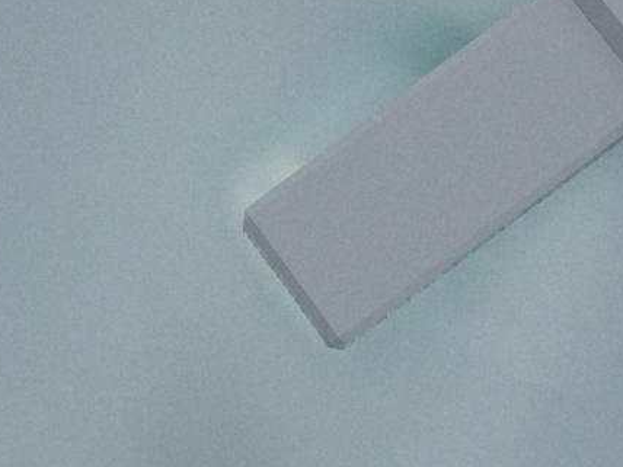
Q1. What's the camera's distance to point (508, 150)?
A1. roughly 62 mm

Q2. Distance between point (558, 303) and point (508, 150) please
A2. roughly 10 mm

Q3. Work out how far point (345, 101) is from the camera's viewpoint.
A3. roughly 64 mm

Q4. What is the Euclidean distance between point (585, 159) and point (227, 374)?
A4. roughly 25 mm

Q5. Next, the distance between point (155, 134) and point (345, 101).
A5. roughly 12 mm

